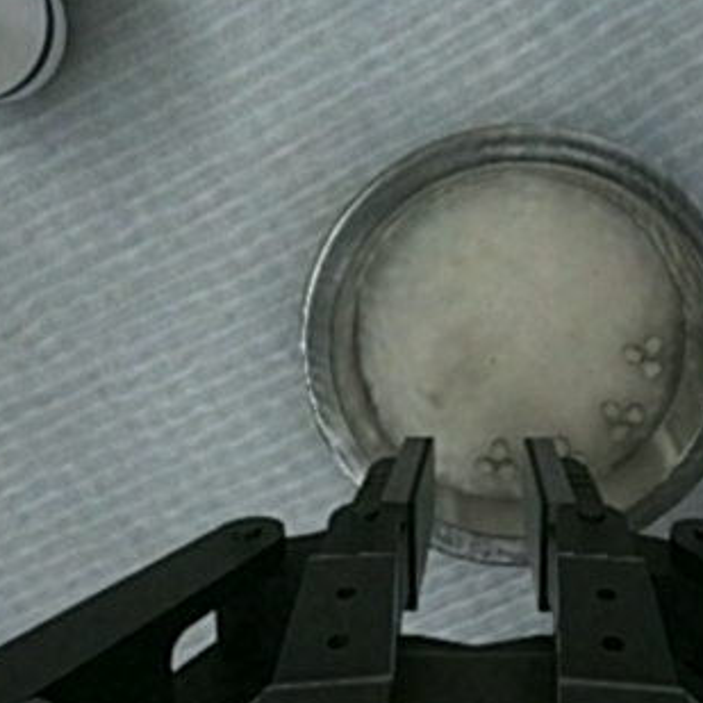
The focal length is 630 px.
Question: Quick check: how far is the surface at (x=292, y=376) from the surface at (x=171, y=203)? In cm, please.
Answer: ~7.5 cm

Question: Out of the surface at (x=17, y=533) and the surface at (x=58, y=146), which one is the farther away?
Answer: the surface at (x=17, y=533)

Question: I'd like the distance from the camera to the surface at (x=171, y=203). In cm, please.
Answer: ~23.8 cm

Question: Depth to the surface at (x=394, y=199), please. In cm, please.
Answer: ~18.1 cm

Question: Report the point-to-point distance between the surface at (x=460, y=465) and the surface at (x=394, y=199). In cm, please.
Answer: ~9.1 cm

